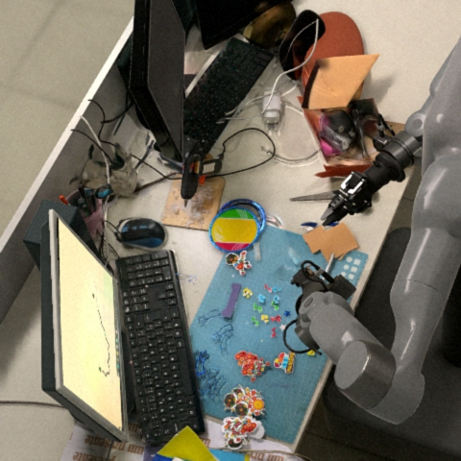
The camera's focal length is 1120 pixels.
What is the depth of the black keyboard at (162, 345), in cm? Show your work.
Physical span: about 12.9 cm
Edges: (128, 351), (190, 341)
Span in pixels = sqrt((190 - 128)^2 + (351 - 341)^2) = 63 px
Distance from the camera = focal length * physical span / span in pixels = 1120 * 12.9 / 63 = 229.3 cm
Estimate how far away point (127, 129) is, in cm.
263.0
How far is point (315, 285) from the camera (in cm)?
207.9
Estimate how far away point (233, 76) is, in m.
2.65
